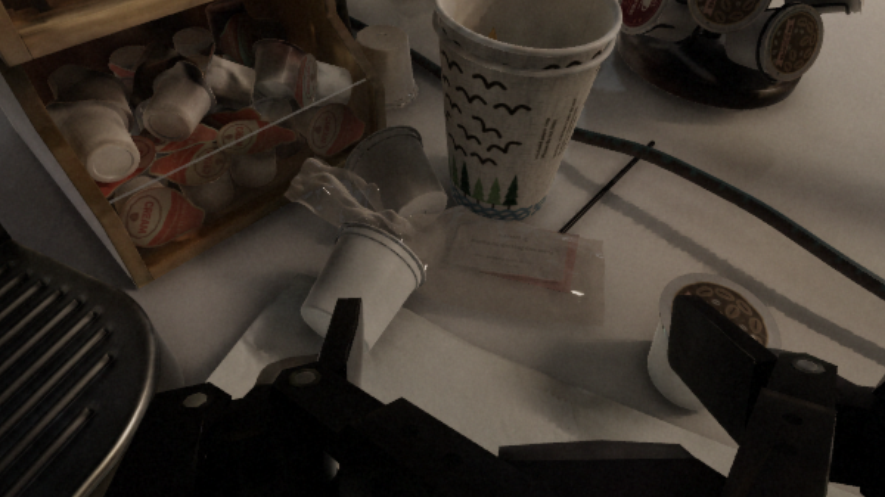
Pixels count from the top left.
1. lateral/vertical alignment correction for point (149, 366)
Tell me briefly.
Shift it 12.9 centimetres to the left and 4.0 centimetres down.
2. How should the TCP move vertically in its camera image, up or down, to point straight at the patterned paper cup at (500, 105)? Tell me briefly.
It has to go up to point at the patterned paper cup at (500, 105).
3. Along the approach direction, how far is the patterned paper cup at (500, 105) past the fingertips? Tell me briefly.
Roughly 10.8 centimetres ahead of the tips.
4. tcp to point (149, 366) along the approach axis, how far
Tell me briefly.
Around 4.7 centimetres forward.
